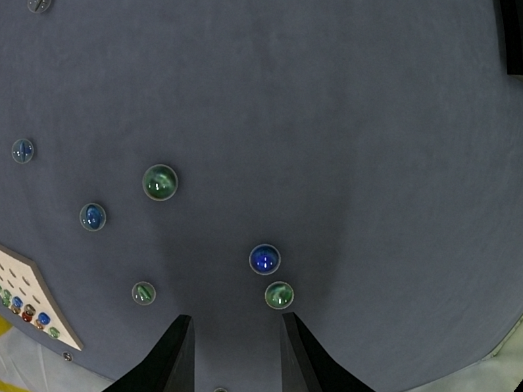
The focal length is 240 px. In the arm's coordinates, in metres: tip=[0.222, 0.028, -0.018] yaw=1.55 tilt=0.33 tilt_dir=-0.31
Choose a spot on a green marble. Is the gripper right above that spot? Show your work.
Green marble: pixel (275, 292)
Going straight down, the gripper lands at: (247, 271)
Error right in the image ≈ 0.014 m
Error up in the image ≈ -0.004 m
Image right, in the arm's axes = (cos(yaw), sin(yaw)) = (cos(1.55), sin(1.55)) = (0.021, 1.000)
Image up, in the arm's axes = (-sin(yaw), cos(yaw)) = (-1.000, 0.021)
Move = error right * image right + error up * image up = 0.014 * (0.021, 1.000) + (-0.004) * (-1.000, 0.021) = (0.004, 0.014) m
New position = tip + move = (0.222, 0.028) + (0.004, 0.014) = (0.226, 0.042) m
Length of the move = sqrt(0.004^2 + 0.014^2) = 0.015 m
Lined up (within 0.02 m)? 0.015 < 0.02, so yes
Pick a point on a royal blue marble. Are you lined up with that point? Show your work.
Royal blue marble: pixel (264, 262)
Going straight down, the gripper lands at: (247, 271)
Error right in the image ≈ 0.008 m
Error up in the image ≈ 0.017 m
Image right, in the arm's axes = (cos(yaw), sin(yaw)) = (cos(1.55), sin(1.55)) = (0.021, 1.000)
Image up, in the arm's axes = (-sin(yaw), cos(yaw)) = (-1.000, 0.021)
Move = error right * image right + error up * image up = 0.008 * (0.021, 1.000) + 0.017 * (-1.000, 0.021) = (-0.017, 0.008) m
New position = tip + move = (0.222, 0.028) + (-0.017, 0.008) = (0.205, 0.036) m
Length of the move = sqrt((-0.017)^2 + 0.008^2) = 0.019 m
Lined up (within 0.02 m)? 0.019 < 0.02, so yes
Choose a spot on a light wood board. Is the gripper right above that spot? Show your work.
Light wood board: pixel (19, 283)
Going straight down, the gripper lands at: (247, 271)
Error right in the image ≈ -0.216 m
Error up in the image ≈ -0.065 m
Image right, in the arm's axes = (cos(yaw), sin(yaw)) = (cos(1.55), sin(1.55)) = (0.021, 1.000)
Image up, in the arm's axes = (-sin(yaw), cos(yaw)) = (-1.000, 0.021)
Move = error right * image right + error up * image up = -0.216 * (0.021, 1.000) + (-0.065) * (-1.000, 0.021) = (0.060, -0.217) m
New position = tip + move = (0.222, 0.028) + (0.060, -0.217) = (0.282, -0.189) m
Length of the move = sqrt(0.060^2 + (-0.217)^2) = 0.225 m
Lined up (within 0.02 m)? 0.225 >= 0.02, so no
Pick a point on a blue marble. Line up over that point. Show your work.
Blue marble: pixel (88, 219)
Going straight down, the gripper lands at: (247, 271)
Error right in the image ≈ -0.075 m
Error up in the image ≈ 0.030 m
Image right, in the arm's axes = (cos(yaw), sin(yaw)) = (cos(1.55), sin(1.55)) = (0.021, 1.000)
Image up, in the arm's axes = (-sin(yaw), cos(yaw)) = (-1.000, 0.021)
Move = error right * image right + error up * image up = -0.075 * (0.021, 1.000) + 0.030 * (-1.000, 0.021) = (-0.032, -0.074) m
New position = tip + move = (0.222, 0.028) + (-0.032, -0.074) = (0.190, -0.046) m
Length of the move = sqrt((-0.032)^2 + (-0.074)^2) = 0.081 m
Lined up to begin with (within 0.02 m)? 0.081 >= 0.02, so no
